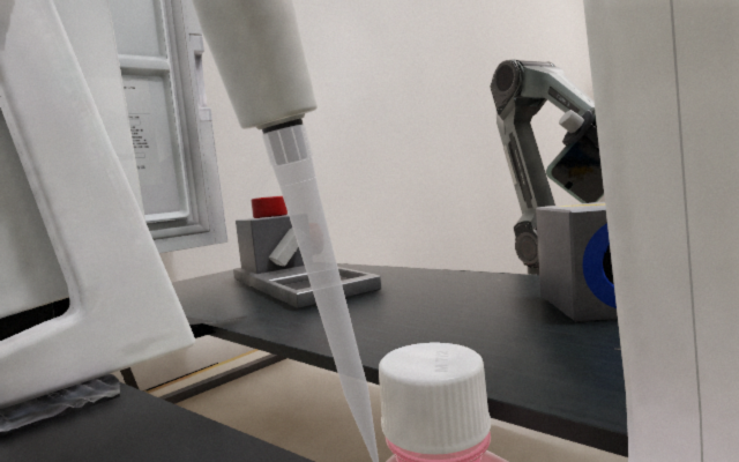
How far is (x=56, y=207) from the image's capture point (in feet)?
0.723

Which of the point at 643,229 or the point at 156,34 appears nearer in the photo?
the point at 643,229

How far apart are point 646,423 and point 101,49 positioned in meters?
0.347

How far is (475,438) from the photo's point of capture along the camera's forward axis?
0.479 ft

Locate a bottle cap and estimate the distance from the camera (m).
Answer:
[428,402], 0.143 m

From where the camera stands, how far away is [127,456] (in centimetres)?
16.1

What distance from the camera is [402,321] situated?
30.5cm

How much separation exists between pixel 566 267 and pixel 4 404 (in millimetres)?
311

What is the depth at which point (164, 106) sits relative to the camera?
0.540 m

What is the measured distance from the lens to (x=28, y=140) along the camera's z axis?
0.697 ft

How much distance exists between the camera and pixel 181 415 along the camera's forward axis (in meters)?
0.188

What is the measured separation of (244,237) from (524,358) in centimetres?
37.7

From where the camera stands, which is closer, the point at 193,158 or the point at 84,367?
the point at 84,367

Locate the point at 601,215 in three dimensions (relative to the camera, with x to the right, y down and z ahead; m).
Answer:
(0.139, -0.009, 0.258)

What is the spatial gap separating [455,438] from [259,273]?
0.378m

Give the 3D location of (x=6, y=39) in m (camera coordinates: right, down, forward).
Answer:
(-0.175, -0.092, 0.207)

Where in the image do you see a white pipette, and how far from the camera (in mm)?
(274, 49), 152 mm

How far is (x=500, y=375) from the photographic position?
0.203 m

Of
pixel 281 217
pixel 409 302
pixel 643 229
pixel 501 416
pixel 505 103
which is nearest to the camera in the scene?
pixel 643 229
